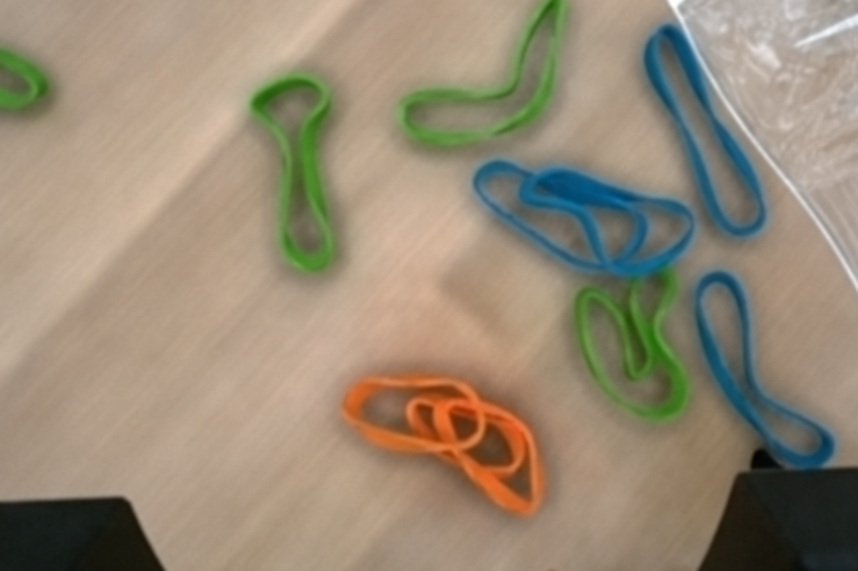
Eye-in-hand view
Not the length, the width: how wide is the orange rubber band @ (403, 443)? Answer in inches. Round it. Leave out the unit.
1
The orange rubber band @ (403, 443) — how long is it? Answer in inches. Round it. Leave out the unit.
2
